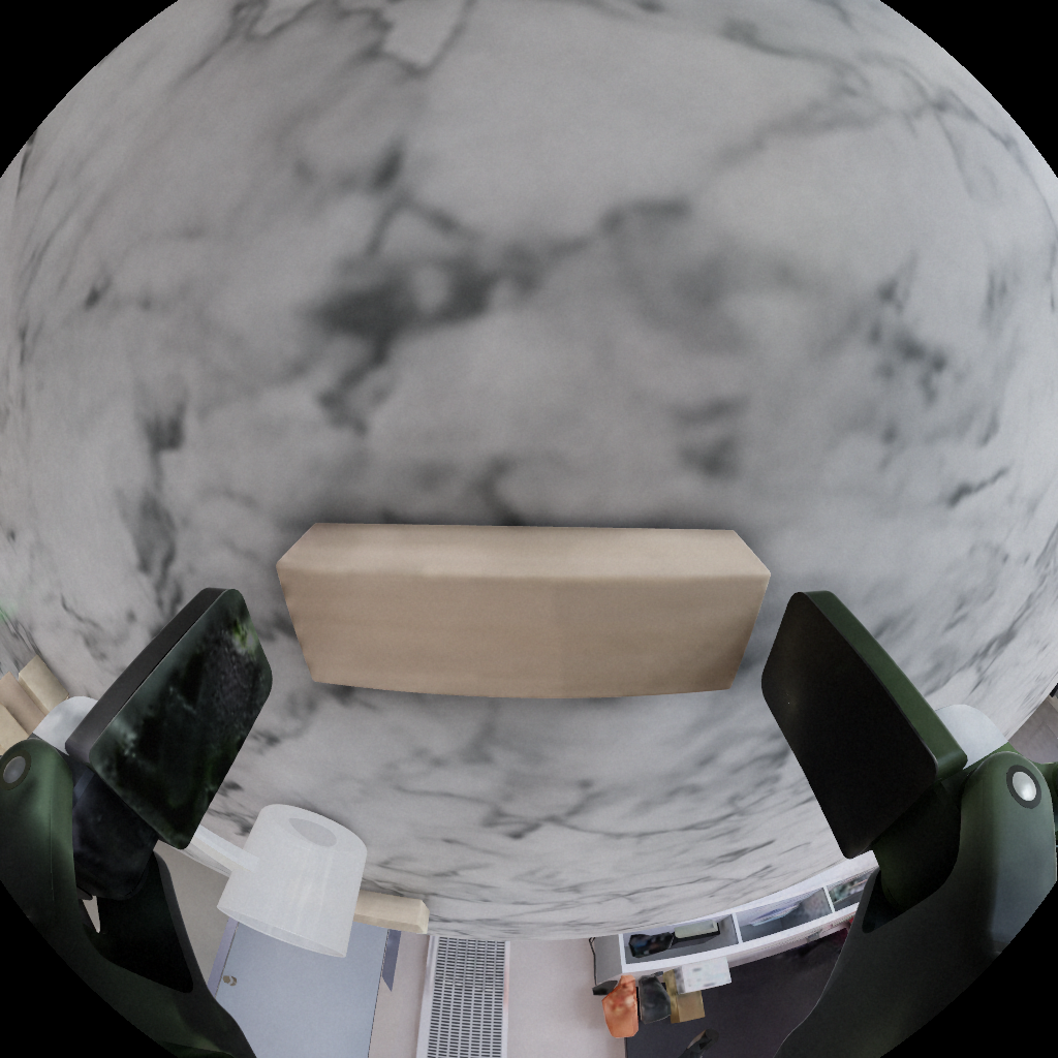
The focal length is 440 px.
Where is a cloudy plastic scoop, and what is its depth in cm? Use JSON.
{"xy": [281, 863], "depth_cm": 9.6}
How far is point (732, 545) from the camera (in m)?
0.066
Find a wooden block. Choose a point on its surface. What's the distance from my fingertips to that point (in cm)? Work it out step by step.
Where the fingertips would meet: at (515, 600), depth ~ 7.5 cm
Wooden block: at (495, 612), depth ~ 6.1 cm
Ahead = object depth - fingertip depth = 6.1 - 7.5 = -1.4 cm
Right of the fingertips ~ -0.2 cm
Down from the fingertips ~ -0.1 cm
Distance = sqrt(ahead**2 + right**2 + down**2) = sqrt((-1.4)**2 + (-0.2)**2 + (-0.1)**2) = 1.4 cm
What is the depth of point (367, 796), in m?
0.112
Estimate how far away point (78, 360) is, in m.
0.055
